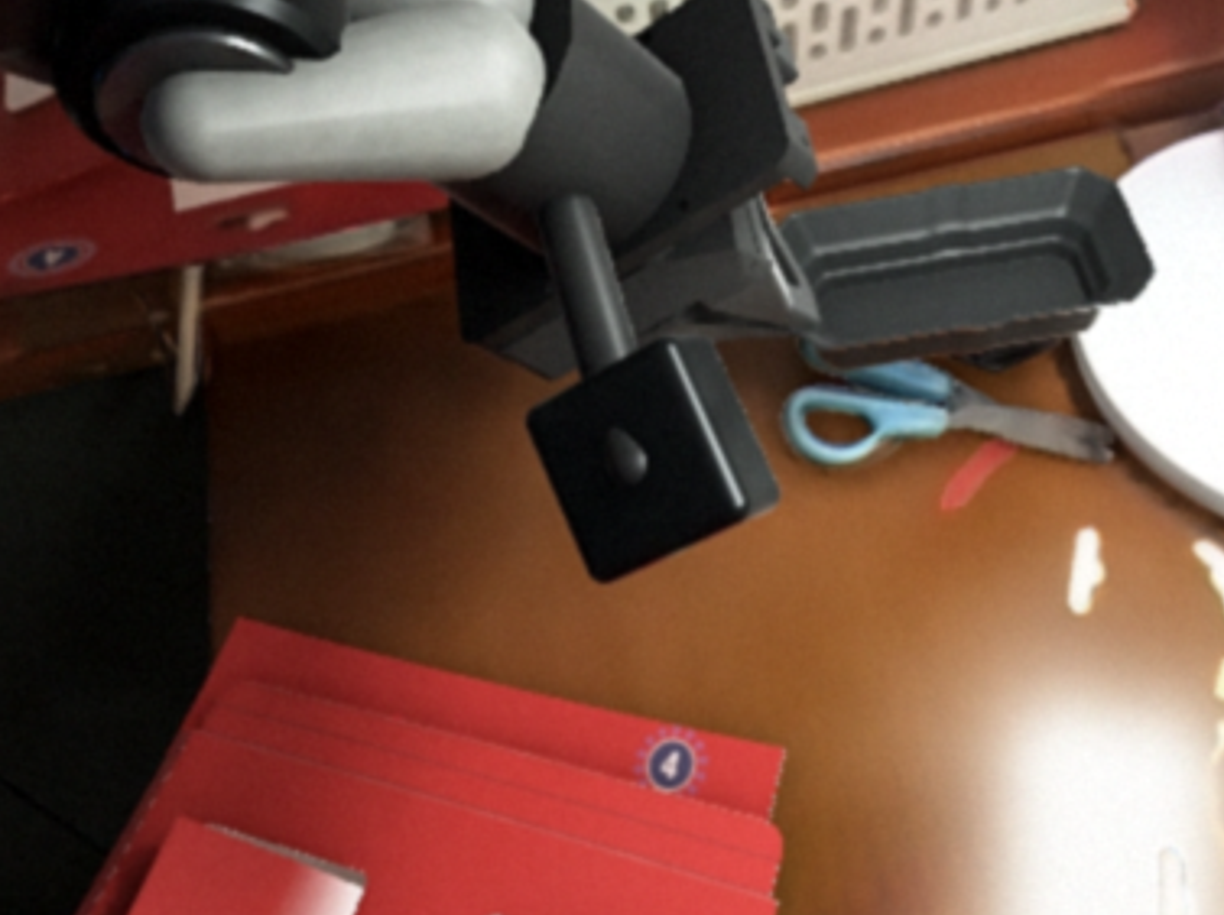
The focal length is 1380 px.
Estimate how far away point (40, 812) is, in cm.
86.5
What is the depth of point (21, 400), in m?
0.558
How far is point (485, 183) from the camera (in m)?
0.309
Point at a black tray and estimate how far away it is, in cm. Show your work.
Position in the image: (1037, 257)
Endpoints: (954, 183), (978, 352)
Apparent size = √((978 - 954)² + (352 - 183)²) = 171 px
Physical size ≈ 5.4 cm
Distance = focal length · physical size / apparent size = 1380 · 5.4 / 171 = 43.6 cm
